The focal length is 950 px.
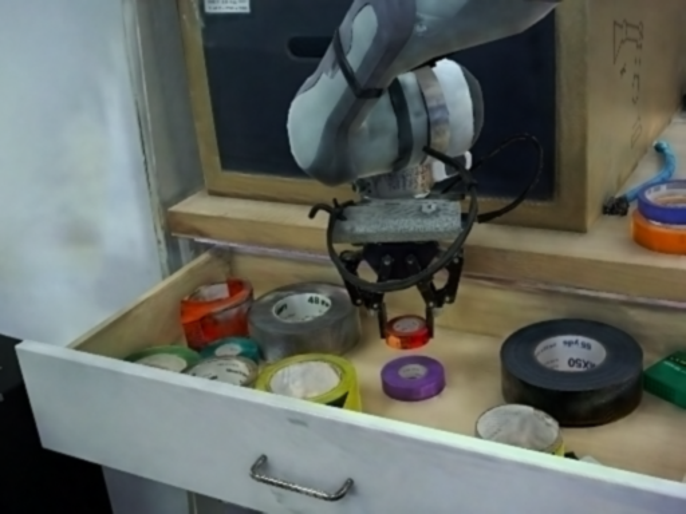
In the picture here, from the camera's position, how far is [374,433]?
0.860m

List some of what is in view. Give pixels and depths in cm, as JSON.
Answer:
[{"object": "purple tape roll", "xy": [433, 372], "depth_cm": 109.2}, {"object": "black tape roll", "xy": [610, 366], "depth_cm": 101.2}, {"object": "blue tape roll", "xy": [650, 190], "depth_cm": 107.5}, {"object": "small red tape roll", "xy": [407, 324], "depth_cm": 108.9}, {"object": "orange tape roll", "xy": [665, 236], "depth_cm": 100.1}]

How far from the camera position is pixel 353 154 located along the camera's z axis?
2.736 ft

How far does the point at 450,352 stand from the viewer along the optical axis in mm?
1167

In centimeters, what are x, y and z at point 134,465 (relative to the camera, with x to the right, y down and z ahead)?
(-23.1, 23.1, 105.8)

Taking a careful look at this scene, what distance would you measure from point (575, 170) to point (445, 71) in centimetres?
26.0

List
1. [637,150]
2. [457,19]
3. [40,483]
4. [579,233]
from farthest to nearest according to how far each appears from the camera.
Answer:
1. [637,150]
2. [40,483]
3. [579,233]
4. [457,19]

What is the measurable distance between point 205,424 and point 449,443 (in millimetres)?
275

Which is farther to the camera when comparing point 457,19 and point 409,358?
point 409,358

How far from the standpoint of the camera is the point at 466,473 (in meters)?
0.825

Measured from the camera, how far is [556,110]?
40.67 inches

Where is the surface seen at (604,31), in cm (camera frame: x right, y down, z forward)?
(28.5, -24.5, 103.6)

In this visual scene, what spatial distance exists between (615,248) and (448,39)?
433 millimetres

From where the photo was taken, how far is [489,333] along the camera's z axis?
1192 millimetres

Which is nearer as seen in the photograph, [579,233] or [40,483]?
[579,233]

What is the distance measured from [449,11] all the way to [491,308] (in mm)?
569

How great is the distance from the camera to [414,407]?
41.91 inches

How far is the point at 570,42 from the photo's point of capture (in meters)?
0.996
